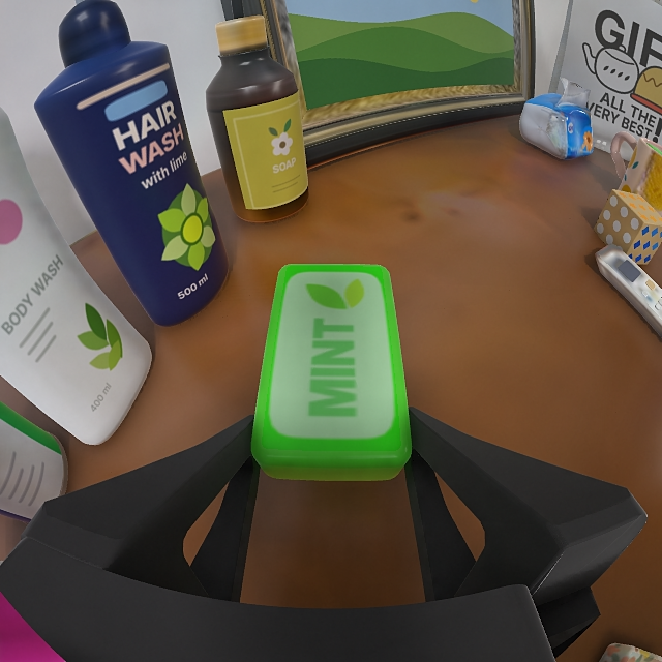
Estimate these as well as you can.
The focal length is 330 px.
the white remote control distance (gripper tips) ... 0.295 metres.
